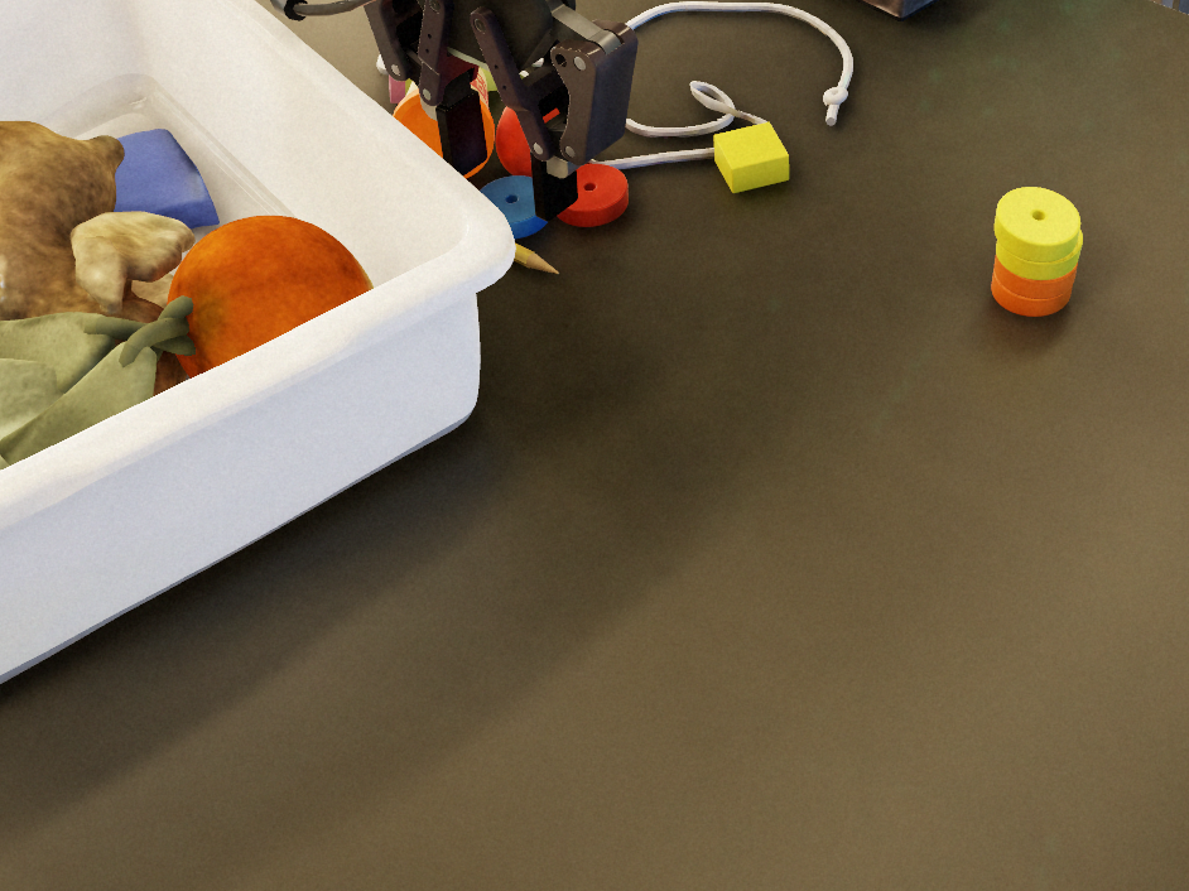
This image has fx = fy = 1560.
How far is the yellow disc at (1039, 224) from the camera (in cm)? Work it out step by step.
Physical size ≈ 3.4 cm
Edges: (996, 216), (1079, 233)
Apparent size = √((1079 - 996)² + (233 - 216)²) = 85 px
Distance = focal length × physical size / apparent size = 1560 × 3.4 / 85 = 62.4 cm
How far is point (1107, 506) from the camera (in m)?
0.587
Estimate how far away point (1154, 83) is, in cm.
80.1
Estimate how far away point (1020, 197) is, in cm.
65.5
